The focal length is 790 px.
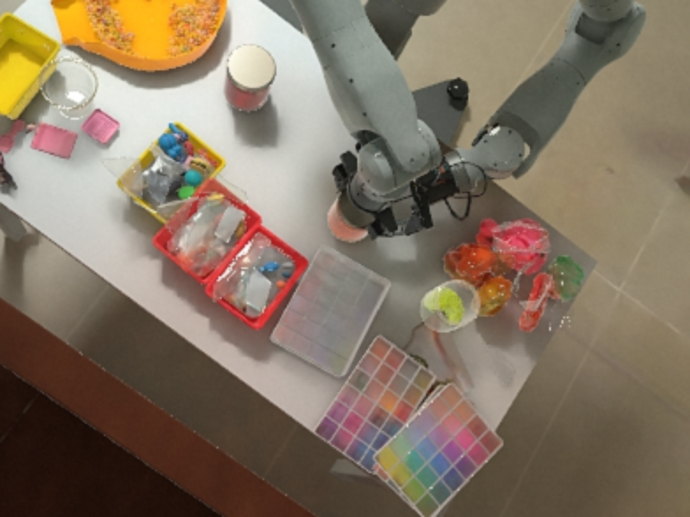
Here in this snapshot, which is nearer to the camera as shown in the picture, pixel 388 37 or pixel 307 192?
pixel 307 192

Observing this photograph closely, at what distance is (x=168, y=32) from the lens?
1.454m

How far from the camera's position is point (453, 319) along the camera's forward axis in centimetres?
144.2

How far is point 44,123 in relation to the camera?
4.476 ft

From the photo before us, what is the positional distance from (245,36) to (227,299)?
0.513m

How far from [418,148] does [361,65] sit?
13.2cm

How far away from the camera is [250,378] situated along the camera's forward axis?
1348 millimetres

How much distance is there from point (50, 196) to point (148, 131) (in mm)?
202

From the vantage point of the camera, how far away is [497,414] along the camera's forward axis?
1.433 meters

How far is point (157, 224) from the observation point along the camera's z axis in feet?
4.503

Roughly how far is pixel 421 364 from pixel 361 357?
0.110m

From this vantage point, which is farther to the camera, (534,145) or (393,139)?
(534,145)

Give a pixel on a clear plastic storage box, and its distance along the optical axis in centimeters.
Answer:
(330,299), 136.6 centimeters

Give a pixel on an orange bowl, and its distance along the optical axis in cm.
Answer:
(148, 39), 144.2 cm

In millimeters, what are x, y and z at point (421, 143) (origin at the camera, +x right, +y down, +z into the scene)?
(103, -154, 1059)

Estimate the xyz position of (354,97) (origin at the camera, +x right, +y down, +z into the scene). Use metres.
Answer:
(0.013, -0.209, 1.029)

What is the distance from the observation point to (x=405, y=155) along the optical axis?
1.050m

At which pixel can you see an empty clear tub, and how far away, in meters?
[55,78], 1.340 meters

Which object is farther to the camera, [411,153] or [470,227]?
[470,227]

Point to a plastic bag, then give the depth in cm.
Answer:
(236, 276), 131.8 cm

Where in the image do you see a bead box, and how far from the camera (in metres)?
(416, 459), 1.337 metres

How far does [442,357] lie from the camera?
143.2 centimetres
